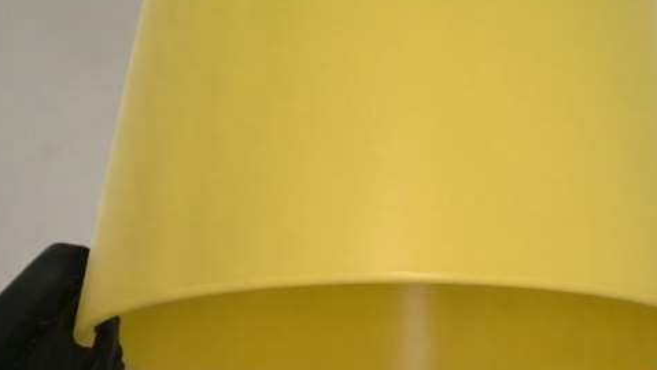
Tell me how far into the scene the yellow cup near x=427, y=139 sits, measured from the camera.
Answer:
That's 9.5 centimetres.
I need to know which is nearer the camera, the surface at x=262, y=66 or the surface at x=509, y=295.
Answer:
It looks like the surface at x=262, y=66 is nearer.
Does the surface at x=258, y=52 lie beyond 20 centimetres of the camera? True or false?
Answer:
false
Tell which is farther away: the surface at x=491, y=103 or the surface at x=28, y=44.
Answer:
The surface at x=28, y=44 is further.
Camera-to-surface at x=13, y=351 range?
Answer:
Maybe 10.6 centimetres.
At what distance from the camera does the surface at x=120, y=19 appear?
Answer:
Approximately 39.2 centimetres.
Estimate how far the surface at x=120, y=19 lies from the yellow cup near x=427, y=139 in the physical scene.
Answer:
I'd say 31.3 centimetres.
